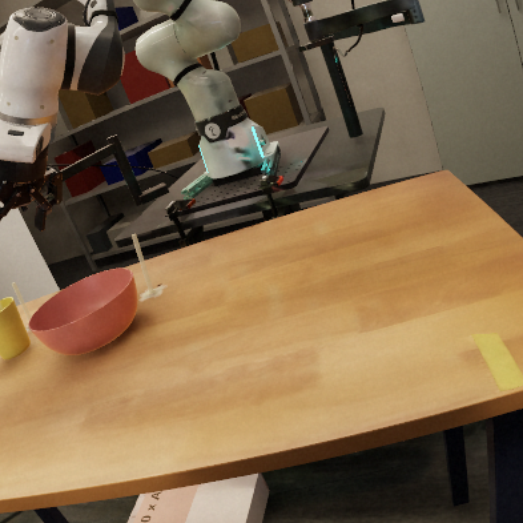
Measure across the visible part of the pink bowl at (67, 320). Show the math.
Actual size ≈ 15.3 cm
Edge pixels: (38, 340), (136, 290)
Size in pixels = √((136 − 38)² + (340 − 290)²) = 110 px
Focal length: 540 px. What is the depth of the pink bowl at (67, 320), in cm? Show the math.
Depth = focal length × actual size / size in pixels = 540 × 15.3 / 110 = 75.1 cm
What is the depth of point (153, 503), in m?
1.411
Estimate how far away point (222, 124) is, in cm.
113.5
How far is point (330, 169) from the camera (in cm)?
107.2
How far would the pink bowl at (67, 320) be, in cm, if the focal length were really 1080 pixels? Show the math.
Depth = focal length × actual size / size in pixels = 1080 × 15.3 / 110 = 150.2 cm
